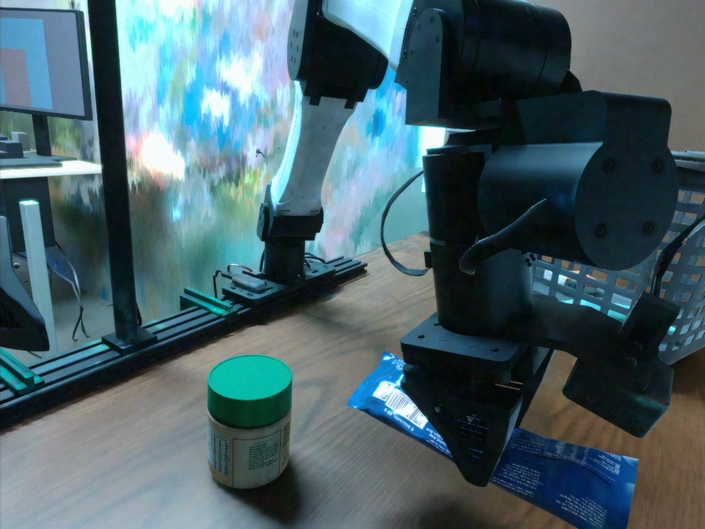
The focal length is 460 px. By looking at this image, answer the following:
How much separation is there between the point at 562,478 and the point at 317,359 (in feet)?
1.089

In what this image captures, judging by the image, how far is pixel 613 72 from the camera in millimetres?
908

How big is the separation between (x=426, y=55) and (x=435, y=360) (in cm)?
16.3

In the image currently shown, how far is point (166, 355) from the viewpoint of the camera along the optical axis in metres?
0.529

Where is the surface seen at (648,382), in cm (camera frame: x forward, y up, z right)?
(21.3, -5.5, 13.9)

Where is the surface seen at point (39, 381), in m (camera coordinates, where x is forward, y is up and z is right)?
(0.425, -0.109, -0.292)

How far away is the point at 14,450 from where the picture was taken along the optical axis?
37.8 centimetres

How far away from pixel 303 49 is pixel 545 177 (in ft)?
1.046

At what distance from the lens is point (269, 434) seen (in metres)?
0.348

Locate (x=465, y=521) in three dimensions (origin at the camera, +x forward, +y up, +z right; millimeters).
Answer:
(350, -198, 87)

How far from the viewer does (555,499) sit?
26.5cm

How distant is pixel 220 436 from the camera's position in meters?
0.345

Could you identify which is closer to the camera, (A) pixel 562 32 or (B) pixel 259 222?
(A) pixel 562 32

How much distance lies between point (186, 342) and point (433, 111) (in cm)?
44.1

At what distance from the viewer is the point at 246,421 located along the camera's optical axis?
0.336 metres

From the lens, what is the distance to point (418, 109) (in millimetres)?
246

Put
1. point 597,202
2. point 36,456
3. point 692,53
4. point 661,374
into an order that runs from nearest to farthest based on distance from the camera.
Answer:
point 597,202
point 661,374
point 36,456
point 692,53

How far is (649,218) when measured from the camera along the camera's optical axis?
18.3 centimetres

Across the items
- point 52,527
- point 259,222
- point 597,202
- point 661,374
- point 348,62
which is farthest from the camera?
point 259,222

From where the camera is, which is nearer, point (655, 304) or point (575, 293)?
point (655, 304)

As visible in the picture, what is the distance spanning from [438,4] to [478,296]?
0.508 ft

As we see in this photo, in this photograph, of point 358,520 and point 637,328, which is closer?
point 637,328

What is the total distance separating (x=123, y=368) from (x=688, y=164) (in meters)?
0.624
